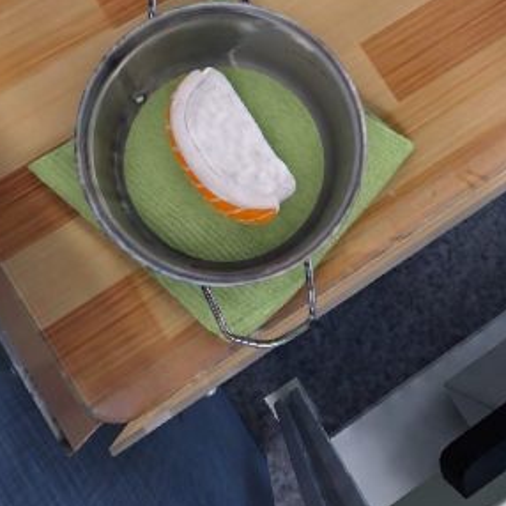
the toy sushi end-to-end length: 5.5 cm
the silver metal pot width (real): 9.9 cm
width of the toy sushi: 2.9 cm
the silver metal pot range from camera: 16.6 cm
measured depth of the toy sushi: 15.0 cm
